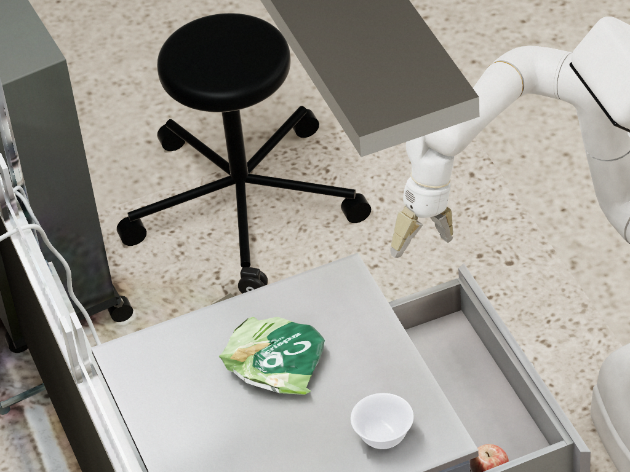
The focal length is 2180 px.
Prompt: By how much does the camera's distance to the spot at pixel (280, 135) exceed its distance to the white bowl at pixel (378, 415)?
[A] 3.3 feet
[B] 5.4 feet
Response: [B] 5.4 feet

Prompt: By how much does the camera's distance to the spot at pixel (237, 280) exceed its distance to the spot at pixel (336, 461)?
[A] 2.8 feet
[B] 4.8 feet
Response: [B] 4.8 feet

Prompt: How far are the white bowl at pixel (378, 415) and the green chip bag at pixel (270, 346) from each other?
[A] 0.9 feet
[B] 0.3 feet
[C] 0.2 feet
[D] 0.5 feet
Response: [A] 0.9 feet

